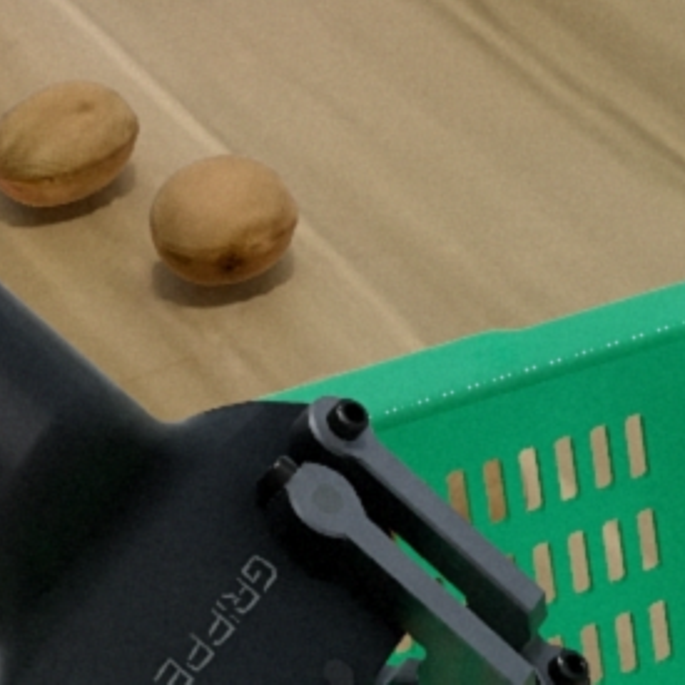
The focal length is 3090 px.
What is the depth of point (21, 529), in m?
0.368
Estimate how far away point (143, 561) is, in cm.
38.6
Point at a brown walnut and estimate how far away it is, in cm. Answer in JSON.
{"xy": [88, 138], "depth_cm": 77.9}
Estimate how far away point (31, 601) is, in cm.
37.0
